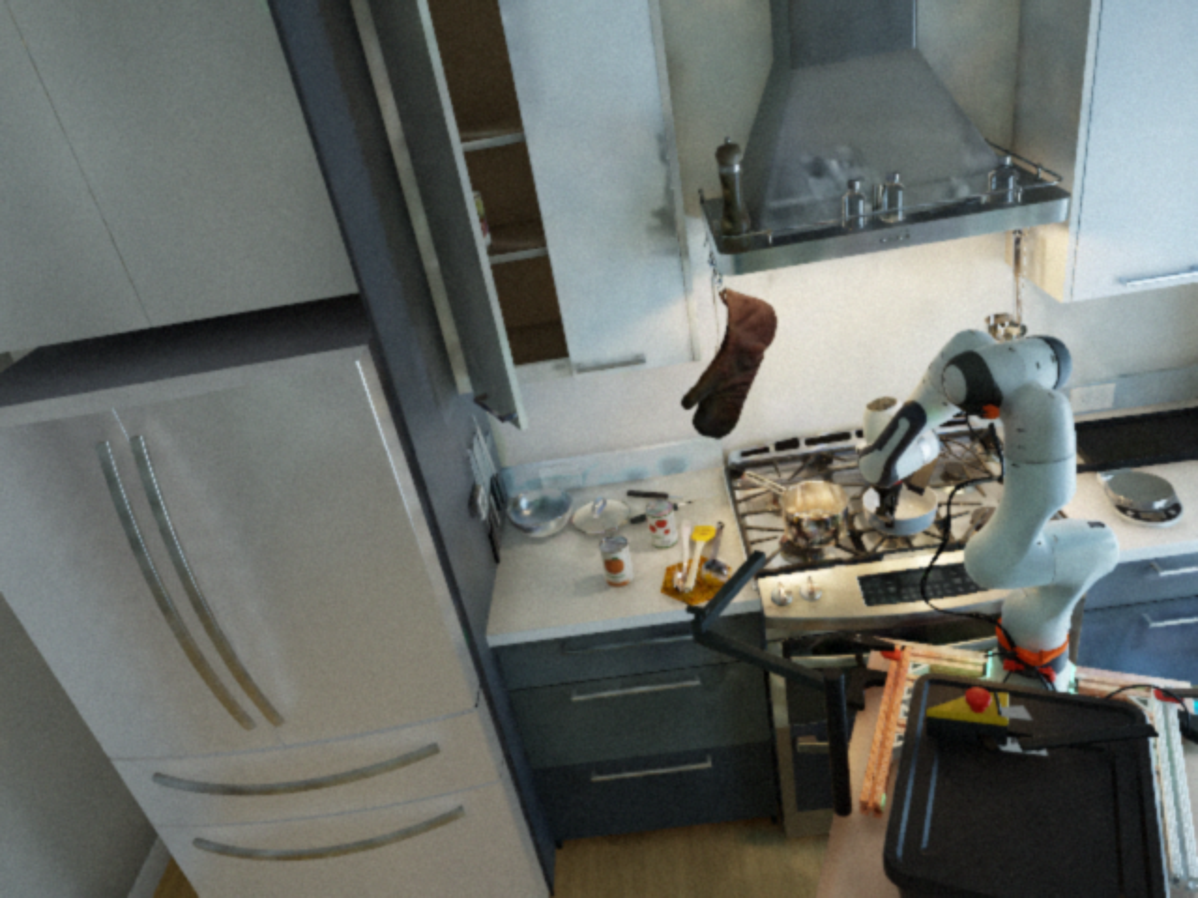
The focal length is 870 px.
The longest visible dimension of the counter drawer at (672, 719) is 0.66 meters.
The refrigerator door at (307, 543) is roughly 0.47 meters across.
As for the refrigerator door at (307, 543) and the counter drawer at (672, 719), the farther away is the counter drawer.
